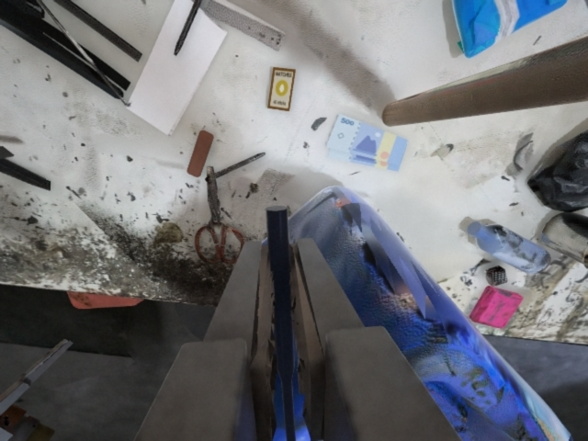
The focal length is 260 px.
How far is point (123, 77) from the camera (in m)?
0.40
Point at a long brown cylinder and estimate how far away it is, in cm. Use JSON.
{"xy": [495, 95], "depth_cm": 21.0}
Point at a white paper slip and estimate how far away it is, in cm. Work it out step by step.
Location: (155, 86)
Endpoints: (145, 120), (203, 11)
Span in pixels = sqrt((203 - 145)^2 + (120 - 11)^2) = 123 px
Real span: about 18.5 cm
Depth = focal length * real span / span in pixels = 260 * 18.5 / 123 = 39.1 cm
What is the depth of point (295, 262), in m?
0.06
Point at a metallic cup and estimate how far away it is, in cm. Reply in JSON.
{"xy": [574, 235], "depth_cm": 46.9}
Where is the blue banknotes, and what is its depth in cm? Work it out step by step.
Location: (353, 130)
Endpoints: (332, 130), (401, 156)
Span in pixels = sqrt((401 - 332)^2 + (156 - 130)^2) = 74 px
Real span: about 13.3 cm
Depth = focal length * real span / span in pixels = 260 * 13.3 / 74 = 46.7 cm
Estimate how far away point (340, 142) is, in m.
0.44
